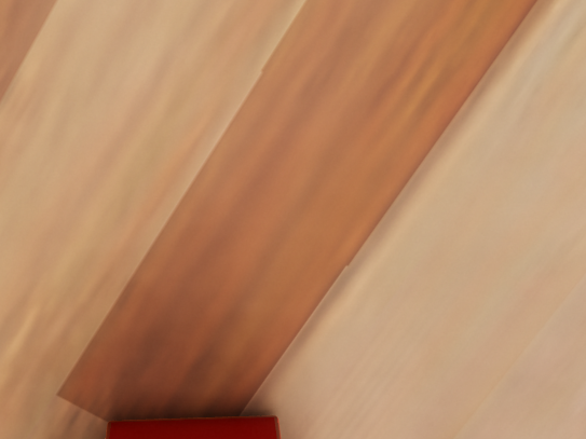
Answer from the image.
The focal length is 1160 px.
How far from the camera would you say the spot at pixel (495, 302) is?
about 18.7cm
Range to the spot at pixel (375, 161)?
about 17.7cm
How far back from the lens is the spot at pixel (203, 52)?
about 17.0cm
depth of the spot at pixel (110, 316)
about 18.2cm
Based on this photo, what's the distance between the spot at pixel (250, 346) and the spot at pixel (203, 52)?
about 4.8cm
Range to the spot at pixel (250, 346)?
about 18.6cm
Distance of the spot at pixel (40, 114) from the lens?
about 17.1cm
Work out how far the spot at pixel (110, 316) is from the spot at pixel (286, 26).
about 5.3cm
